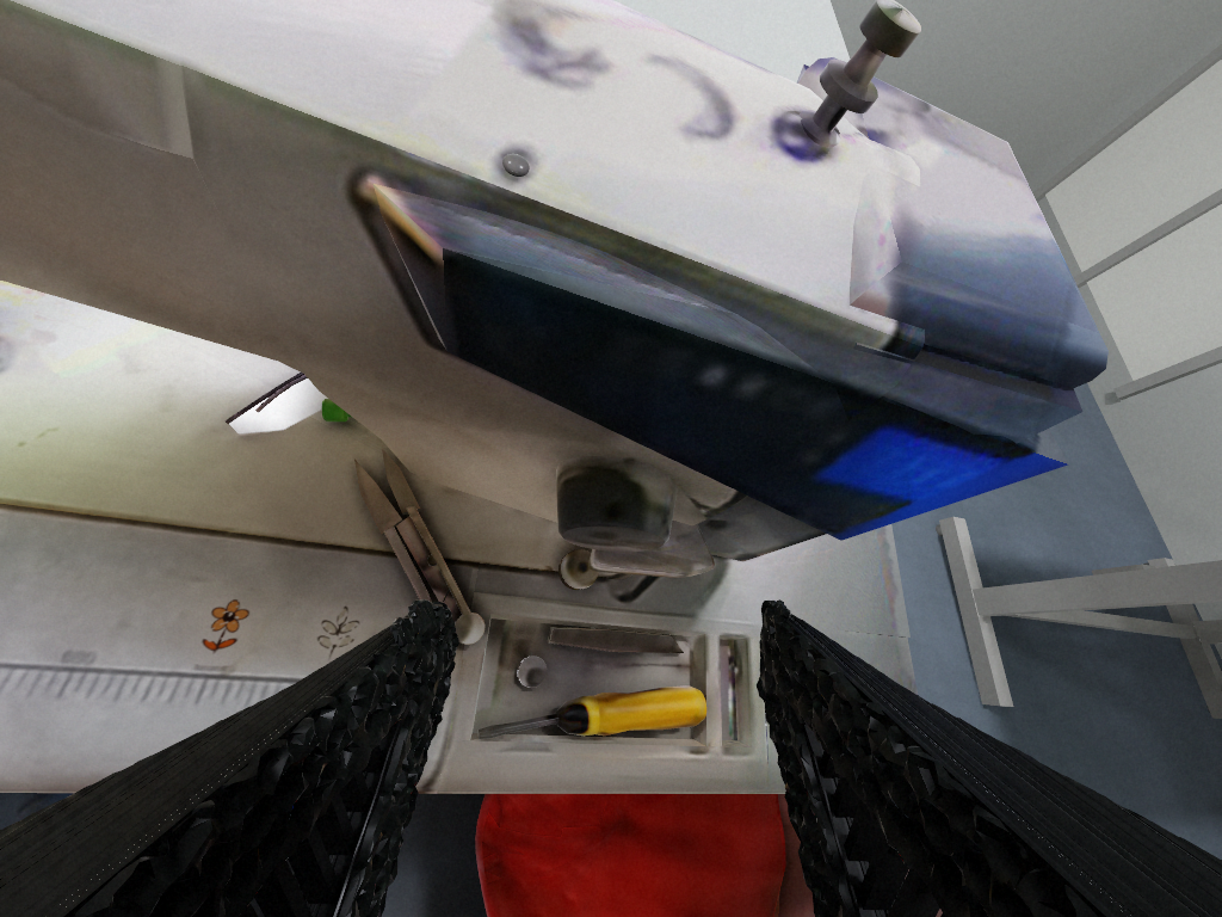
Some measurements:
(1) Edge to edge, how wide is the dark cylindrical knob at <633, 515>? Use a full sentence.
Solution: The breadth of the dark cylindrical knob at <633, 515> is about 49 millimeters.
(2) Compute the depth of the dark cylindrical knob at <633, 515> in camera coordinates. Use a full sentence.
Solution: The distance between the lens and the dark cylindrical knob at <633, 515> is 177 millimeters.
